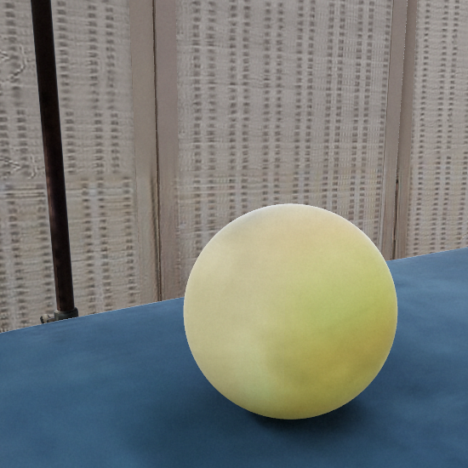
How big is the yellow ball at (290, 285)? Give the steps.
Real size: about 5.7 cm
Endpoints: (290, 204), (290, 419)
Apparent size = 419 - 204 = 215 px
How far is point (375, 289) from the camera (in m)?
0.12
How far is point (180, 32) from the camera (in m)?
0.78
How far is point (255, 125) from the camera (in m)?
0.87
